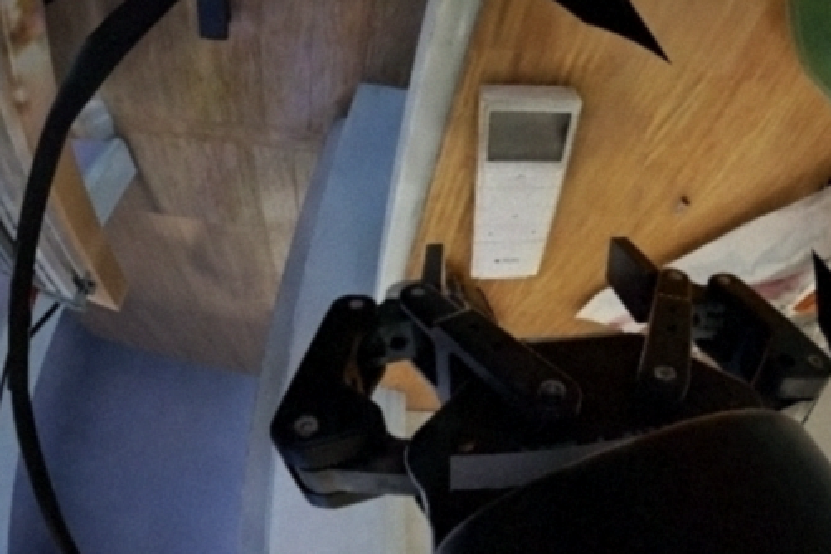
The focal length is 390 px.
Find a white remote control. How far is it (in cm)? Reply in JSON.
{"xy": [500, 246], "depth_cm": 22.2}
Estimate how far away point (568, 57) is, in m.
0.149
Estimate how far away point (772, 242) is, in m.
0.208
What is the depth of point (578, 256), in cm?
25.8
